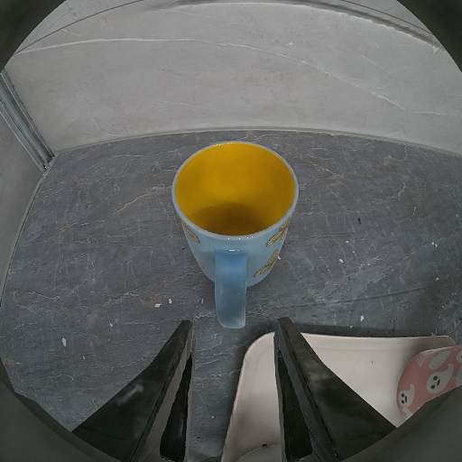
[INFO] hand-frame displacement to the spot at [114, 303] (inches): left: 5.1, down: 3.8 and forward: 3.8
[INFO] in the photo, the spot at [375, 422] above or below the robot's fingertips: below
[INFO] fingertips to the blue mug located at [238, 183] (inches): 5.8
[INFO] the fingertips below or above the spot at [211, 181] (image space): below
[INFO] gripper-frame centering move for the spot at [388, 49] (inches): right: 9.5 and up: 8.6
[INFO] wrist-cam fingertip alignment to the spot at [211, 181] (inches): left: 0.7 and up: 0.9
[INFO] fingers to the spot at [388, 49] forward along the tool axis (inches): 10.8
